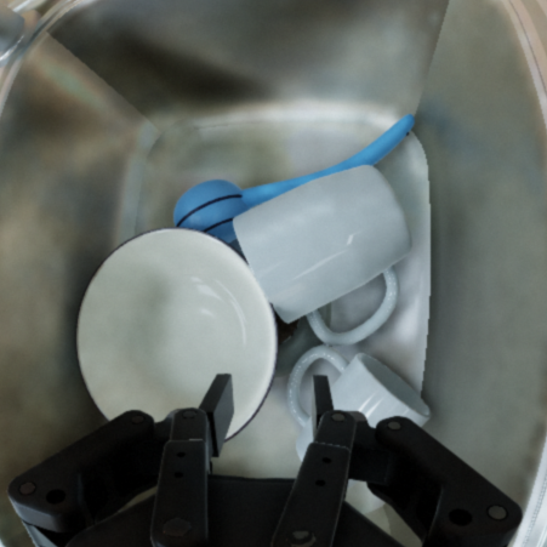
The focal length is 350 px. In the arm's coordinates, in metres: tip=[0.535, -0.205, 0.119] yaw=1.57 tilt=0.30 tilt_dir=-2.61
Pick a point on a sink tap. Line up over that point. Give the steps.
Sink tap: pixel (0, 34)
Where the gripper would land: (301, 368)
Gap right in the picture ≈ -0.176 m
Gap up in the picture ≈ 0.227 m
Picture right, in the arm's axes = (cos(yaw), sin(yaw)) = (cos(1.57), sin(1.57)) = (0.001, 1.000)
Picture up, in the arm's axes = (-sin(yaw), cos(yaw)) = (-1.000, 0.001)
Move = gap right × picture right + gap up × picture up = -0.176 × (0.001, 1.000) + 0.227 × (-1.000, 0.001) = (-0.227, -0.176) m
Goal = tip + move = (0.535, -0.205) + (-0.227, -0.176) = (0.308, -0.381) m
Distance to move = √((-0.227)² + (-0.176)²) = 0.287 m
Lined up before moving (within 0.02 m)? 0.287 ≥ 0.02, so no
